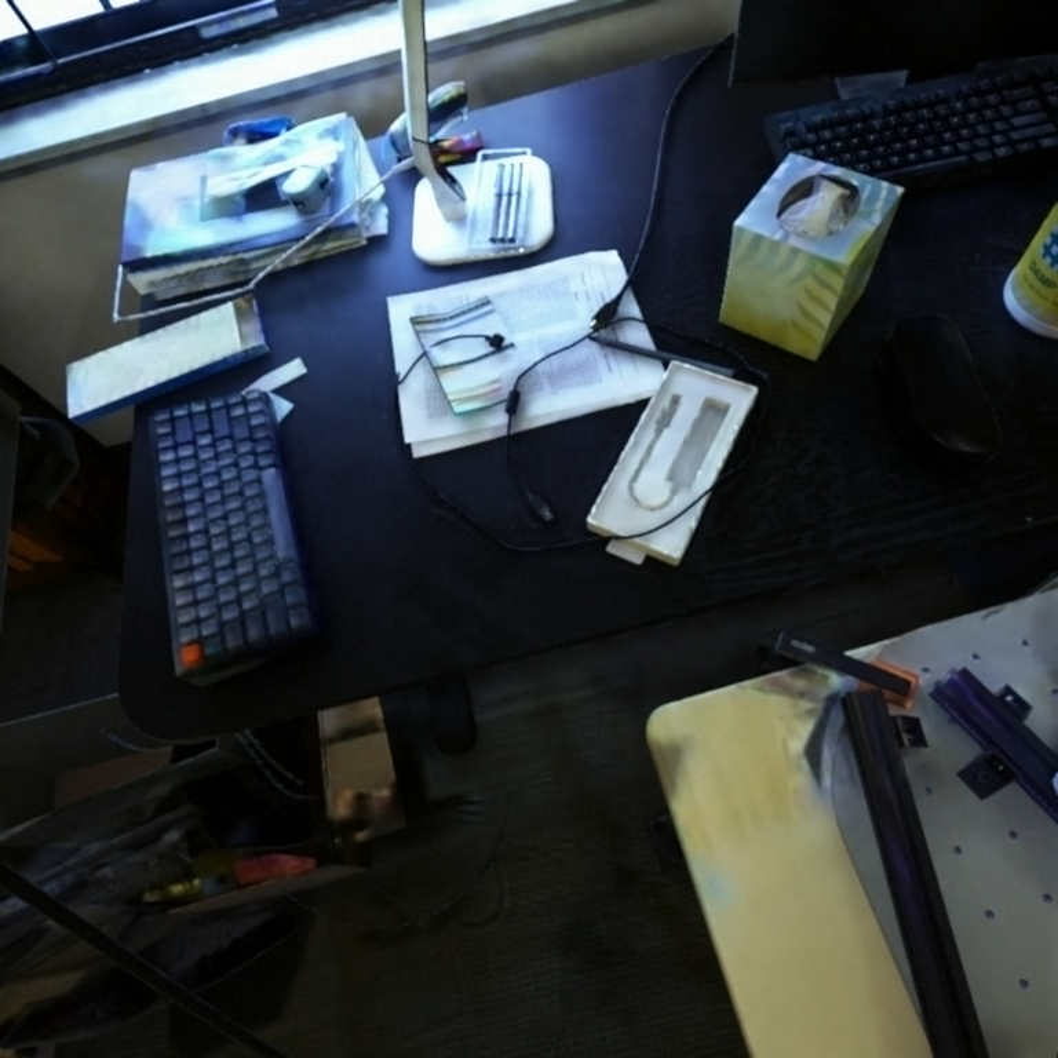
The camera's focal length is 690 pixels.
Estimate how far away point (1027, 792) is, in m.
0.492
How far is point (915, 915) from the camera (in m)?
0.450
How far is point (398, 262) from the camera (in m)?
0.876
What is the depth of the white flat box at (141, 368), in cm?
80.3
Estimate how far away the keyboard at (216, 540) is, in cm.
64.6
